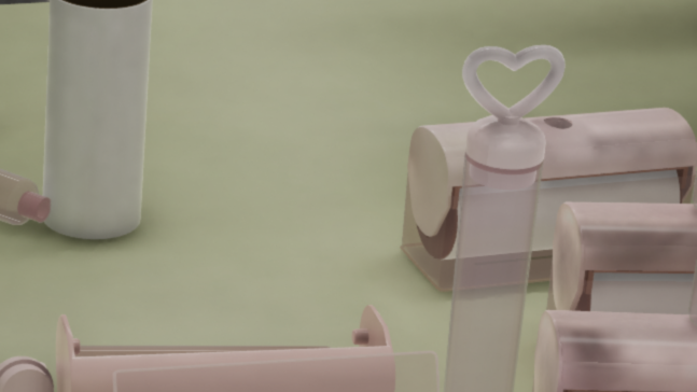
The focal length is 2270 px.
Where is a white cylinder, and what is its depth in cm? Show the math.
Position in the image: (103, 85)
Edge pixels: (46, 105), (146, 109)
Size in the image = sqrt((146 - 46)**2 + (109 - 105)**2) = 100 px
Real size ~ 4.0 cm
Distance = focal length * real size / size in the image = 2270 * 4.0 / 100 = 90.8 cm
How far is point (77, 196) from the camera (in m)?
0.919
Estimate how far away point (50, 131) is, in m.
0.918
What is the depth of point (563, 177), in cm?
90.5
